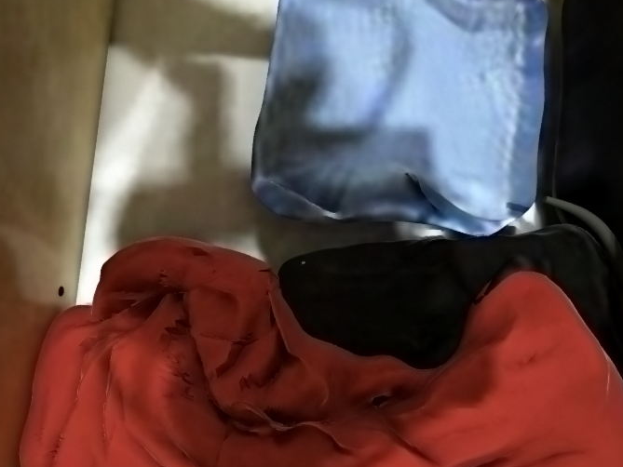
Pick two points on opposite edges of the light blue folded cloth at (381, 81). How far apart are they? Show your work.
Physical span ≈ 20.5 cm
Edge pixels: (268, 72), (544, 96)
Span in pixels = sqrt((544 - 268)^2 + (96 - 72)^2) = 277 px
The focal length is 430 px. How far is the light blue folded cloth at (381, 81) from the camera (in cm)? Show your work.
Distance = focal length * physical span / span in pixels = 430 * 20.5 / 277 = 31.8 cm
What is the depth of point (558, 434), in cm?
20.8
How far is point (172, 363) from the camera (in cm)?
24.2
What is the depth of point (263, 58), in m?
0.347
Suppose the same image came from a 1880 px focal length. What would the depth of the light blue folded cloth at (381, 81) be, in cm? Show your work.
Distance = focal length * physical span / span in pixels = 1880 * 20.5 / 277 = 139.1 cm
